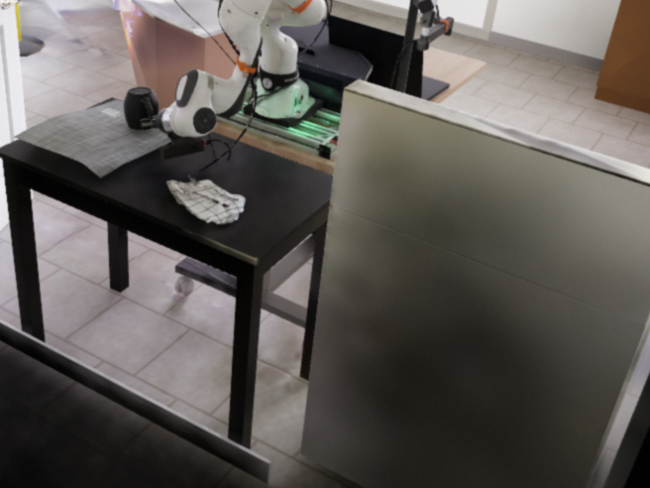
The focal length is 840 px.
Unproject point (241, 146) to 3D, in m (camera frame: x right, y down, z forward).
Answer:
(-0.255, -0.297, 2.566)

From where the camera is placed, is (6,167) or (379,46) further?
(379,46)

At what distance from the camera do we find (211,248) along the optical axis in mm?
2151

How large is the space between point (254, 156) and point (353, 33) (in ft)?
2.251

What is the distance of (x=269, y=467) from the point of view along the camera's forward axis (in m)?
2.387

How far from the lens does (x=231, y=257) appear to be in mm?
2130

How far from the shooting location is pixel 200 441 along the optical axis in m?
2.496

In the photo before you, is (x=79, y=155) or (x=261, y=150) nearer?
(x=79, y=155)

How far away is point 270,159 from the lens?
2514mm

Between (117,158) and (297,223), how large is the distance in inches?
22.29

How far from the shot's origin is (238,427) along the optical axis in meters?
2.410

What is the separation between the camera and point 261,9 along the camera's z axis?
2.138 metres

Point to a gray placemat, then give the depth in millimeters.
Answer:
(101, 152), 2379 millimeters

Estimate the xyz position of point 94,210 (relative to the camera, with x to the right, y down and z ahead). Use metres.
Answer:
(-0.636, -0.092, 2.315)

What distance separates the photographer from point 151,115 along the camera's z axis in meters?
2.485

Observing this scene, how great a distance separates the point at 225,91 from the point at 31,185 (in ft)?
2.094

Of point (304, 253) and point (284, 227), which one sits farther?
point (304, 253)

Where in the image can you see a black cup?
(147, 103)

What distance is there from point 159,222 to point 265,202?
29.7cm
